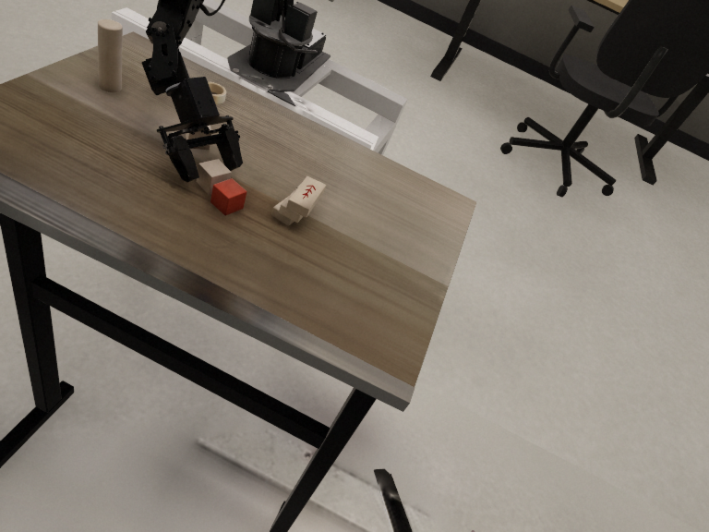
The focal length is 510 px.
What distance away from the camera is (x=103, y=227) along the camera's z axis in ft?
1.777

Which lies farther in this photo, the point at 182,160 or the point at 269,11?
the point at 269,11

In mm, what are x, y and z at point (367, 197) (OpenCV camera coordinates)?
(19, -99, 744)

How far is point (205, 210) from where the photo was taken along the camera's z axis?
61.7 cm

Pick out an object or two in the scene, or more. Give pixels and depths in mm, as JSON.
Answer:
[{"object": "white block", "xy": [309, 187], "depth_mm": 643}, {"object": "tall cylinder", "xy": [113, 66], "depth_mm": 697}, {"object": "red cube", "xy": [228, 191], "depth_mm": 610}]

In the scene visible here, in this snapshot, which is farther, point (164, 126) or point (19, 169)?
point (164, 126)

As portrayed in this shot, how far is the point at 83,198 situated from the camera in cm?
56.8

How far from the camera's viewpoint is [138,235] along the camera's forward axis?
555 millimetres

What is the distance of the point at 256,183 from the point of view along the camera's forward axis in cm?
68.4

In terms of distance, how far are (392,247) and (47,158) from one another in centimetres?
42.6

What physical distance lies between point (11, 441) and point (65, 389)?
13.8cm

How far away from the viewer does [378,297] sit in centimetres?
60.7

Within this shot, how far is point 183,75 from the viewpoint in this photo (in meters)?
0.606

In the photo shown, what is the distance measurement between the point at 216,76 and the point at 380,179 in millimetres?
327

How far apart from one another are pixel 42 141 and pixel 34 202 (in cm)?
11.6

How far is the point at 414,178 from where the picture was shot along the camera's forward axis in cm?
82.0

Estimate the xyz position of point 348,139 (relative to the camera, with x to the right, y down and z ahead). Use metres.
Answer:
(-0.010, -0.205, 0.839)

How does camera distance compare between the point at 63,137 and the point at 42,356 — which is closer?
the point at 63,137
